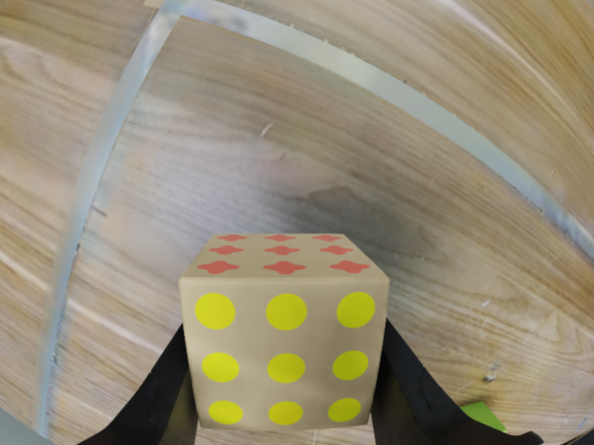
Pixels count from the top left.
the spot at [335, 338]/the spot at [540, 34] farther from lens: The spot at [540, 34]
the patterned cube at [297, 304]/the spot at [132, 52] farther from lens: The spot at [132, 52]
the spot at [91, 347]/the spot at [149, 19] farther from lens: The spot at [91, 347]
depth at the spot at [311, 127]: 0.199 meters
